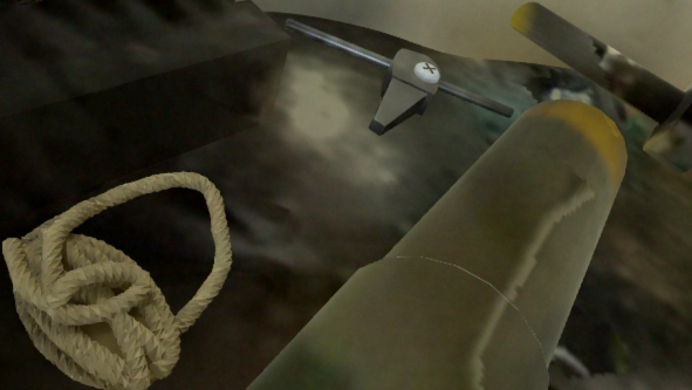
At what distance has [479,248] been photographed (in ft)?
0.407

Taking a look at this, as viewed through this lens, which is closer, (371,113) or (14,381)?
(14,381)

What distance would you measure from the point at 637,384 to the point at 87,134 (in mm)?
144

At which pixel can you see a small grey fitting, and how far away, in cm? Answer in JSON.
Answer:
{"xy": [409, 79], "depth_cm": 21.5}

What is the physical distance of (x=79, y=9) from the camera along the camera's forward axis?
139 mm

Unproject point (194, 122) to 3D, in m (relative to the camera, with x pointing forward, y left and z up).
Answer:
(0.162, 0.036, 0.017)

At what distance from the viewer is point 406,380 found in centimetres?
9.3

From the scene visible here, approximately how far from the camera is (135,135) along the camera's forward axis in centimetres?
14.9

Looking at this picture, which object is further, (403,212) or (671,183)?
(671,183)

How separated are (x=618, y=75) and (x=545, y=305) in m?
0.151

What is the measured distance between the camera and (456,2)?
0.243 meters

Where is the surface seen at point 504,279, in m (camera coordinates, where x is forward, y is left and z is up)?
(0.119, -0.027, -0.015)

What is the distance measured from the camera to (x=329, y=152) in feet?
0.633

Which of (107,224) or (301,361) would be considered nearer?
(301,361)

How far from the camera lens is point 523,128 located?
178 mm

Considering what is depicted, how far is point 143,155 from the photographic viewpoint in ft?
0.510

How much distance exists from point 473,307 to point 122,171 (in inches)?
3.43
